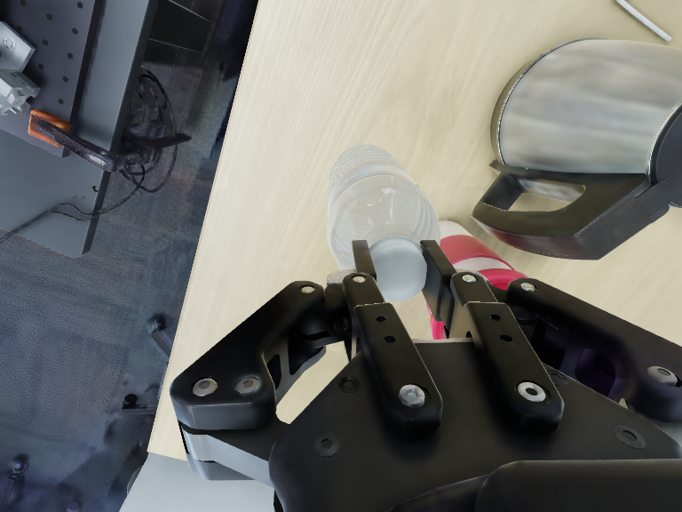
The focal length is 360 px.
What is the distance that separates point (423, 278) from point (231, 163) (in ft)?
1.005

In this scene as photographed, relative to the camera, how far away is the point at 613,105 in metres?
0.235

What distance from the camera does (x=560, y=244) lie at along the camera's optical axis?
249 mm

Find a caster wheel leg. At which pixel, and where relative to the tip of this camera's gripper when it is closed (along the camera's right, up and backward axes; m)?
(159, 328), offset (-0.747, -0.287, -1.241)

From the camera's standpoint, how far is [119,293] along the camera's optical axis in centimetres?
142.1

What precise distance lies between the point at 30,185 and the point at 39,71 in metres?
0.144

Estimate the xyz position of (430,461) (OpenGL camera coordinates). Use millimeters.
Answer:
(17, -39, -67)

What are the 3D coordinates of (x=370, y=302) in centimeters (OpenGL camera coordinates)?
(0.9, -1.5, -11.1)

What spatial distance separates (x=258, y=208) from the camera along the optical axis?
1.367 feet

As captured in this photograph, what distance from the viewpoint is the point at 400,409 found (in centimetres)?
7.0

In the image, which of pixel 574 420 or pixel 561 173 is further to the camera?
pixel 561 173

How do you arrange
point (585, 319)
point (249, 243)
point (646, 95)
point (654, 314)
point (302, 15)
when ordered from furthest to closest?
point (654, 314), point (249, 243), point (302, 15), point (646, 95), point (585, 319)

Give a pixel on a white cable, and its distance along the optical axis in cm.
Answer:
(638, 16), 33.1 cm

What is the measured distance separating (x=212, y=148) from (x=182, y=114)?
167mm

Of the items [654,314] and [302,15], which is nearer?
[302,15]

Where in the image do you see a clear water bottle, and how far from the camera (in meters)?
[380,196], 0.179 meters

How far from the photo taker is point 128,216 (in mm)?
1282

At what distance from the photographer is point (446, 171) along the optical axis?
1.306 feet

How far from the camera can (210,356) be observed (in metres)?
0.089

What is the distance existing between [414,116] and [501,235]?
15.7 cm
